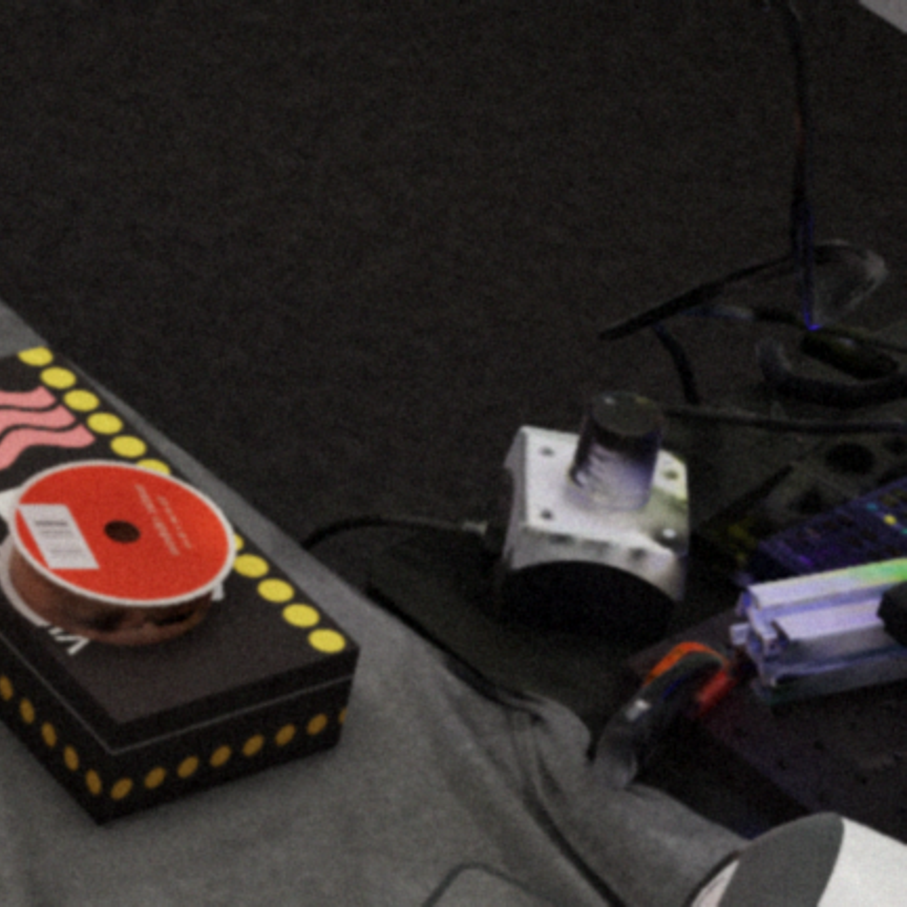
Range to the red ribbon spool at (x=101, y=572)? ~200 centimetres
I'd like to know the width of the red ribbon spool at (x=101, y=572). ~10 centimetres
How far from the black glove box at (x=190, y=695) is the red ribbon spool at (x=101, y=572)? ~7 centimetres
